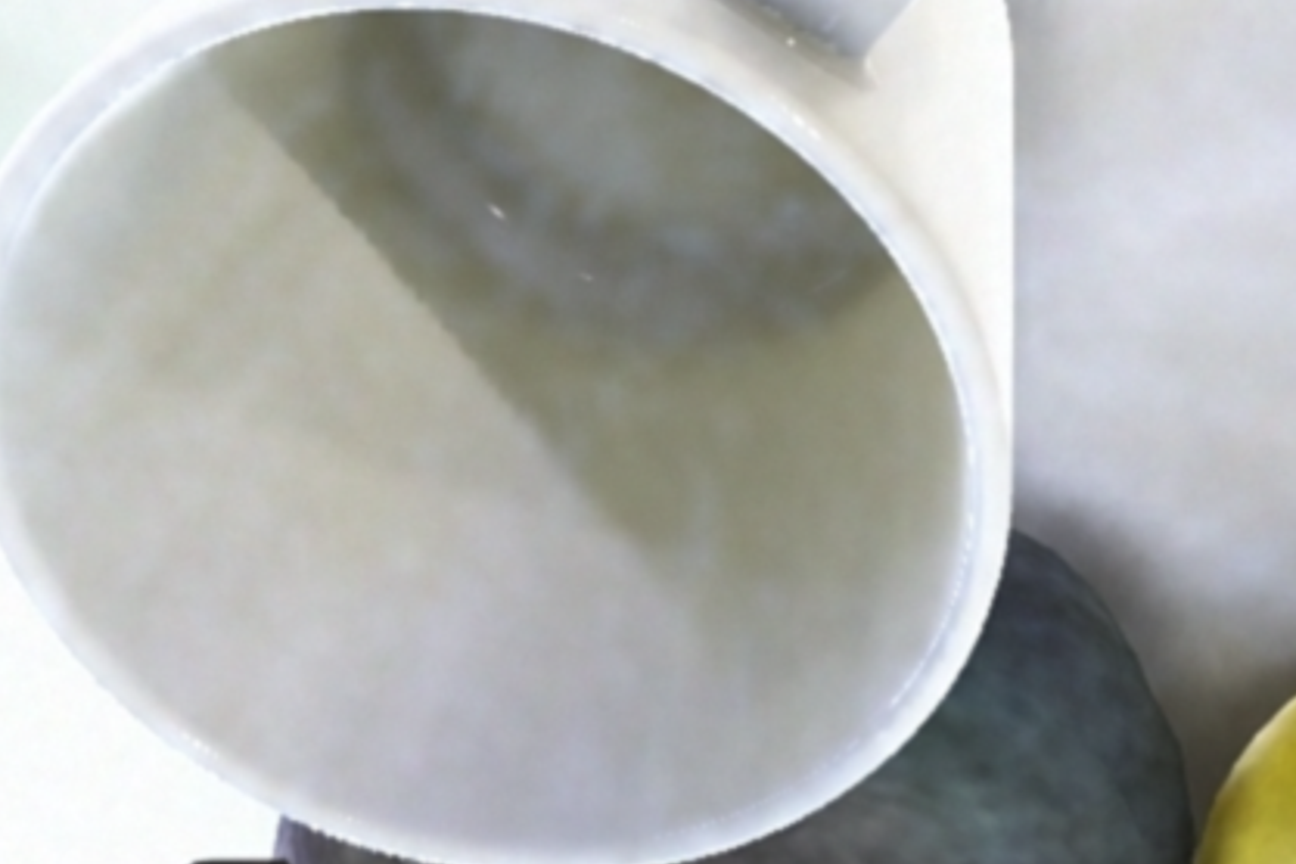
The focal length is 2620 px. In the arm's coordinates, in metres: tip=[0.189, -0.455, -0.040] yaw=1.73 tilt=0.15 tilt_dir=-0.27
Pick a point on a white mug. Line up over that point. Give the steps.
White mug: at (458, 396)
Going straight down, the gripper lands at: (968, 504)
Error right in the picture ≈ -0.062 m
Error up in the picture ≈ -0.027 m (as if seen from straight overhead; perspective puts the point's pixel above the landing spot)
Picture right, in the arm's axes = (cos(yaw), sin(yaw)) = (cos(1.73), sin(1.73)) = (-0.159, 0.987)
Picture up, in the arm's axes = (-sin(yaw), cos(yaw)) = (-0.987, -0.159)
Move = error right * picture right + error up * picture up = -0.062 * (-0.159, 0.987) + (-0.027) * (-0.987, -0.159) = (0.037, -0.057) m
Target = tip + move = (0.189, -0.455) + (0.037, -0.057) = (0.226, -0.512) m
Distance to move = sqrt(0.037^2 + (-0.057)^2) = 0.068 m
Lined up already (within 0.02 m)? 0.068 >= 0.02, so no
